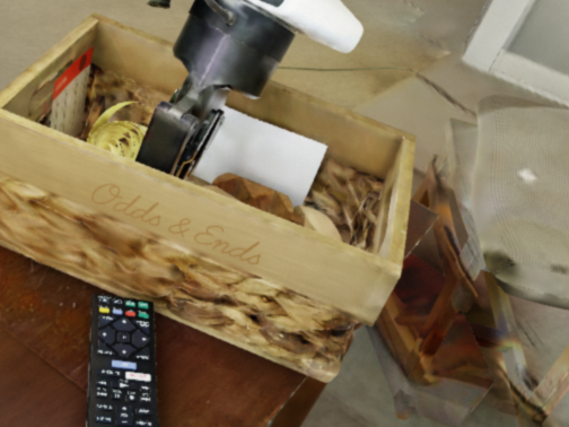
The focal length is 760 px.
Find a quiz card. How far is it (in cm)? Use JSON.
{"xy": [68, 110], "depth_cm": 65.8}
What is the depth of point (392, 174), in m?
0.623
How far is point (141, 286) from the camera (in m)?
0.558
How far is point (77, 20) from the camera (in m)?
2.125
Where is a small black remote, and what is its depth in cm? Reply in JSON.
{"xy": [131, 329], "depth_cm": 52.8}
